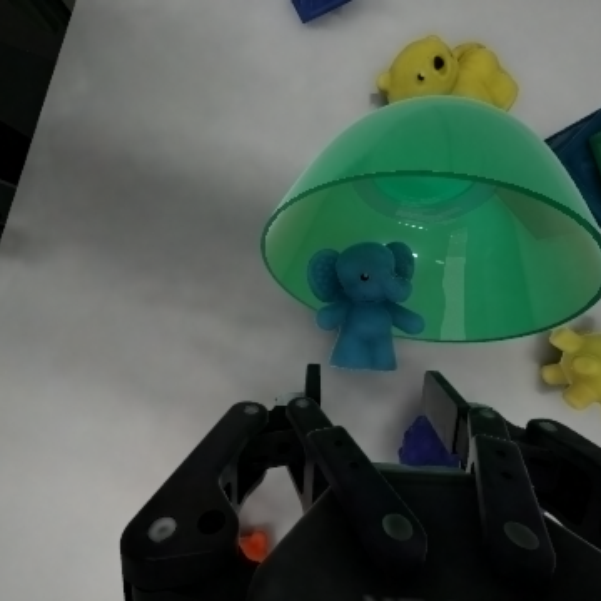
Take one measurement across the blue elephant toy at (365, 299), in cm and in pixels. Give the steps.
Actual size ≈ 8.2 cm
Opposite edges: (356, 244), (378, 370)
Size in the image = sqrt((378 - 356)^2 + (370 - 244)^2) = 128 px
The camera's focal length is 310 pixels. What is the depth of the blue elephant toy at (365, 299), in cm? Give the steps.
Depth = focal length * actual size / size in the image = 310 * 8.2 / 128 = 19.9 cm
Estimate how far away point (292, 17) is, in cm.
22.2
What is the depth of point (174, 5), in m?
0.21
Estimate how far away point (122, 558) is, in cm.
6.2
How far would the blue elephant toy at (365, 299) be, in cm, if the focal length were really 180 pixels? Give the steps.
Depth = focal length * actual size / size in the image = 180 * 8.2 / 128 = 11.5 cm
